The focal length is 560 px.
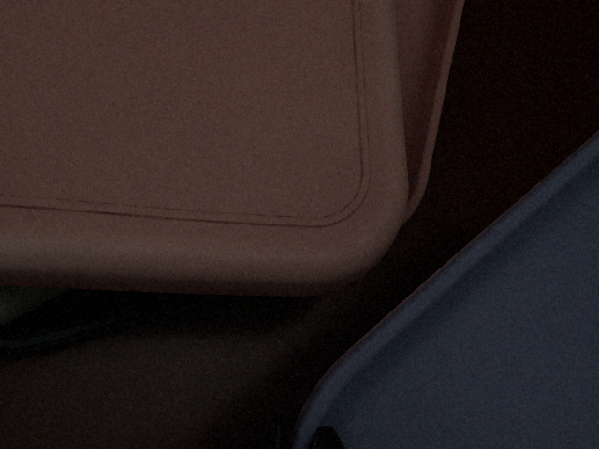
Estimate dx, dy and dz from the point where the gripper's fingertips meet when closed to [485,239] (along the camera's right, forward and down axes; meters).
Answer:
(0.038, 0.010, -0.039)

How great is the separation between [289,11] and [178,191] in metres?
0.07

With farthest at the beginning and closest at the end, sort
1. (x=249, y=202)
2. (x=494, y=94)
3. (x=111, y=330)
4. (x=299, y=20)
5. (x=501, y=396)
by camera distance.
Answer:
1. (x=494, y=94)
2. (x=111, y=330)
3. (x=299, y=20)
4. (x=249, y=202)
5. (x=501, y=396)

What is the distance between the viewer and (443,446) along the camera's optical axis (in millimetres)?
117

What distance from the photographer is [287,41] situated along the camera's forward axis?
0.535 feet

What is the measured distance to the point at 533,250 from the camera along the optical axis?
132 mm

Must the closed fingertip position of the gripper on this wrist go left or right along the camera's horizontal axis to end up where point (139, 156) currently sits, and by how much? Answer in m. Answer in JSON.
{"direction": "left", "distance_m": 0.040}

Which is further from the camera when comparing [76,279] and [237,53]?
[237,53]

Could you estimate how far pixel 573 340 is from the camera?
0.422ft

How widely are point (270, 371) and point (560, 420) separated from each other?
0.10 m

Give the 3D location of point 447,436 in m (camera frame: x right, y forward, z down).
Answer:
(0.031, 0.118, 0.045)

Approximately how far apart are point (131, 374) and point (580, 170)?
14.7cm

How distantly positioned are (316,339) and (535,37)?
19.2cm

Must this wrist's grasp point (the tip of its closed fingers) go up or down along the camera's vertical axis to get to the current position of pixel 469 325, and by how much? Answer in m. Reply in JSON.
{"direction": "up", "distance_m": 0.020}

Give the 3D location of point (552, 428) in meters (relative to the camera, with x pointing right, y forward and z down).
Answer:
(0.056, 0.123, 0.045)

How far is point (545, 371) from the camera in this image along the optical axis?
0.13 meters

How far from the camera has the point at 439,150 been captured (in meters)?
0.25

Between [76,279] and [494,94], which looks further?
[494,94]

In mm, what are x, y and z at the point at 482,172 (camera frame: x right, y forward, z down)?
(82, 249, -23)

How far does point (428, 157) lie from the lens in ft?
0.61

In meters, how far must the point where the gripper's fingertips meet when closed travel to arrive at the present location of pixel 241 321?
0.10

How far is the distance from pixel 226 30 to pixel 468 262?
9.5 cm

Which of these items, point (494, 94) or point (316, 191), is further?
point (494, 94)

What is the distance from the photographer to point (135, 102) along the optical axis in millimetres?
145

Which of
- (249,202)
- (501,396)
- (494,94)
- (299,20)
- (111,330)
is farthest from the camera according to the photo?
(494,94)

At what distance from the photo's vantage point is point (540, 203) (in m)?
0.12

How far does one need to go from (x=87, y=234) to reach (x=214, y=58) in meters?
0.06
